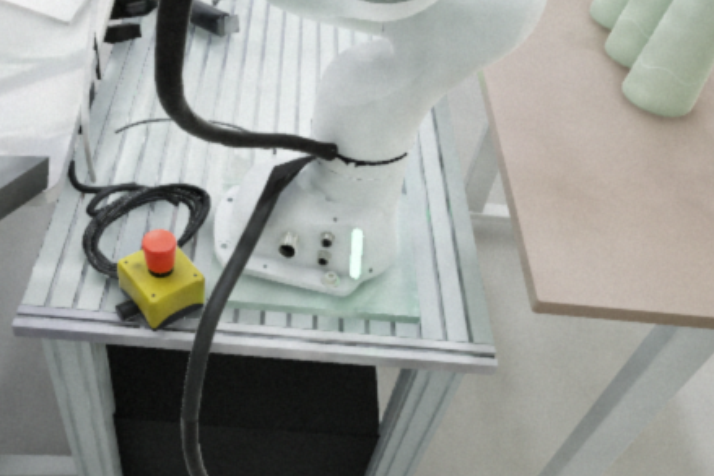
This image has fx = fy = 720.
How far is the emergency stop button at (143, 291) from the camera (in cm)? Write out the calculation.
Physical span ≈ 9.5 cm
Endpoints: (117, 311), (188, 259)
Span in pixels = √((188 − 117)² + (311 − 259)²) = 88 px
Depth = focal length × physical span ÷ span in pixels = 720 × 9.5 ÷ 88 = 77.7 cm
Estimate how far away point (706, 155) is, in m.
0.85
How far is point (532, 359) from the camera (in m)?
1.77
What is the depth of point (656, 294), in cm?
69.4
